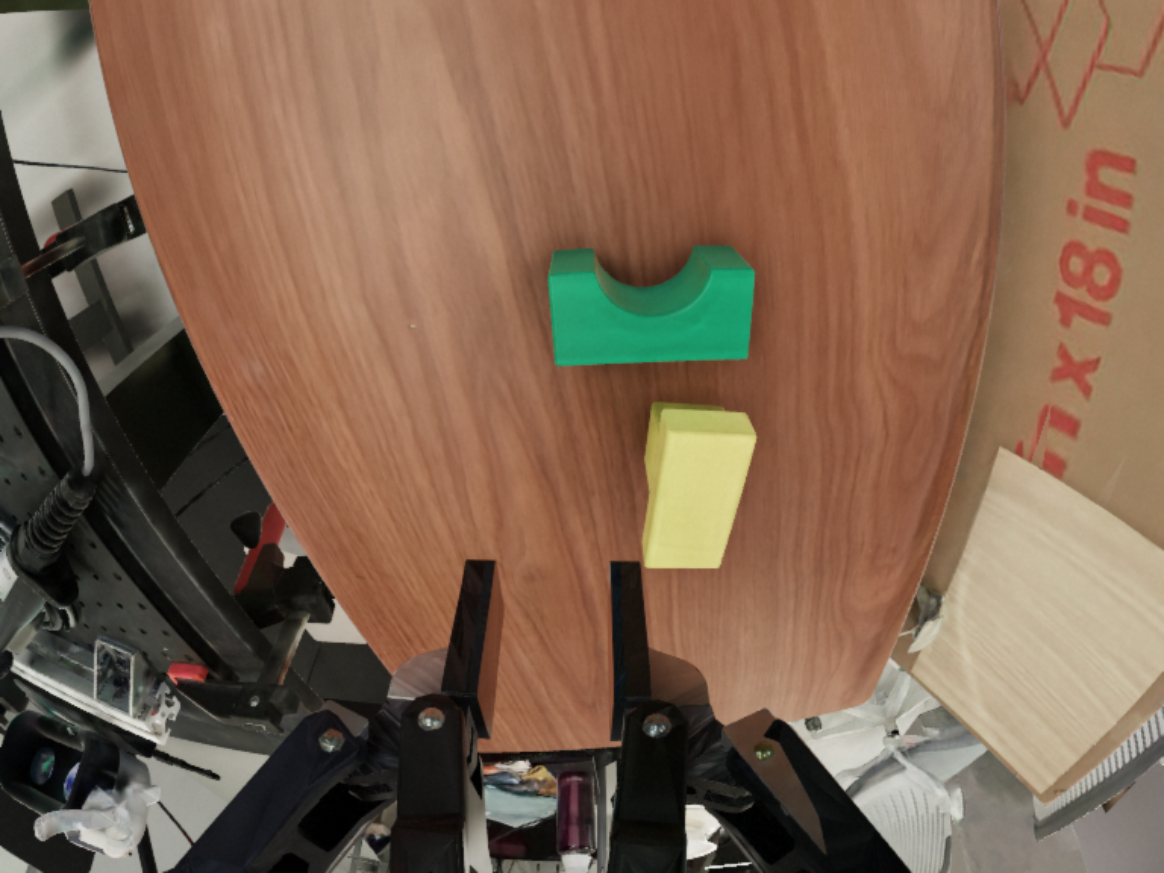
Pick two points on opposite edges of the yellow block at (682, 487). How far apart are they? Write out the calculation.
True size ≈ 3.0 cm
Edge pixels: (651, 483), (740, 497)
Size in the image = sqrt((740 - 651)^2 + (497 - 483)^2) = 90 px
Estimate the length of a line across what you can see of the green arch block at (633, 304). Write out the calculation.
True size ≈ 6.1 cm
Edge pixels: (550, 308), (753, 300)
Size in the image = sqrt((753 - 550)^2 + (308 - 300)^2) = 203 px
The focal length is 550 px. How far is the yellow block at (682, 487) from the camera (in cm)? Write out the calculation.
Depth = focal length * true size / size in the image = 550 * 3.0 / 90 = 18.3 cm
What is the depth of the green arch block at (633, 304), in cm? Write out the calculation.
Depth = focal length * true size / size in the image = 550 * 6.1 / 203 = 16.5 cm
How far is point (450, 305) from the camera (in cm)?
18.9
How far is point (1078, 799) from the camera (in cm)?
55.0
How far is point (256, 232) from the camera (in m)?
0.170
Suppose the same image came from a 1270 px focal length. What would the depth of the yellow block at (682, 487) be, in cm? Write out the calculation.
Depth = focal length * true size / size in the image = 1270 * 3.0 / 90 = 42.3 cm
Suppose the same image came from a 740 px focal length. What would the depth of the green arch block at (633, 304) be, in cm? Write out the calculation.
Depth = focal length * true size / size in the image = 740 * 6.1 / 203 = 22.2 cm
